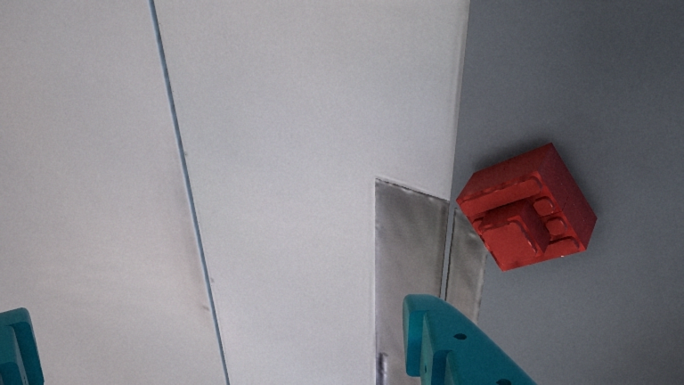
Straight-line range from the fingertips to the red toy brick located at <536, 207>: 4.8 in.
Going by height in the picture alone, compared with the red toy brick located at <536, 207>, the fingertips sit lower.
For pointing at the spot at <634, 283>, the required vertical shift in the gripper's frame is down.
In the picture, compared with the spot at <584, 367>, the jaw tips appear higher.
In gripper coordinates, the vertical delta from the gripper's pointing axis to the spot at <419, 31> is 0.6 in up.
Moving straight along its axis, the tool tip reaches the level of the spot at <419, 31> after 5.4 in.
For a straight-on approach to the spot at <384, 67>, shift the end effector 0.8 in right and 0.0 in up.
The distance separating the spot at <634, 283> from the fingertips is 6.5 in.
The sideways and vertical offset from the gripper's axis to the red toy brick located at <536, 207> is 2.6 in right and 1.3 in down.
